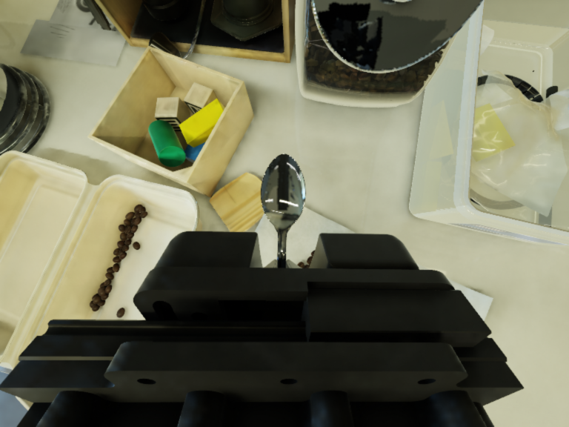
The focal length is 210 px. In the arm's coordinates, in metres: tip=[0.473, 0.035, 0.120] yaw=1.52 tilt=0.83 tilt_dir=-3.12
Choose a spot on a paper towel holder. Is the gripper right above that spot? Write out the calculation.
Paper towel holder: at (17, 101)
Spot straight below the gripper: (285, 259)
Offset right in the image ≈ -0.371 m
Offset up in the image ≈ 0.207 m
Image right, in the arm's axes = (cos(yaw), sin(yaw)) = (cos(1.52), sin(1.52)) = (0.051, 0.999)
Image up, in the arm's axes = (-sin(yaw), cos(yaw)) = (-0.999, 0.051)
Move = offset right * image right + offset up * image up = -0.371 * (0.051, 0.999) + 0.207 * (-0.999, 0.051) = (-0.226, -0.360) m
Goal = tip + move = (0.473, 0.035) + (-0.226, -0.360) = (0.247, -0.325) m
Distance to move = sqrt((-0.226)^2 + (-0.360)^2) = 0.425 m
Lined up (within 0.02 m)? 0.425 >= 0.02, so no
